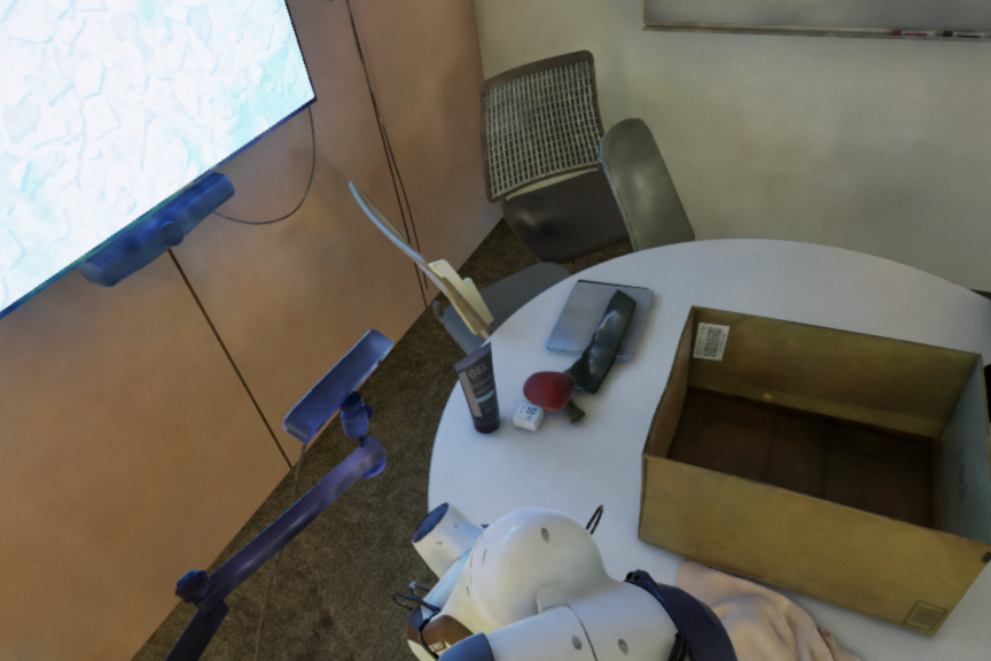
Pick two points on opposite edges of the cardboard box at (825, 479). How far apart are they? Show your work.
True size: about 44.2 cm
Endpoints: (791, 590), (871, 335)
Apparent size = sqrt((871 - 791)^2 + (590 - 335)^2) = 267 px
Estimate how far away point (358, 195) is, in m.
1.648
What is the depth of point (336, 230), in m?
2.193
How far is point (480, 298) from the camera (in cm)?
161.6
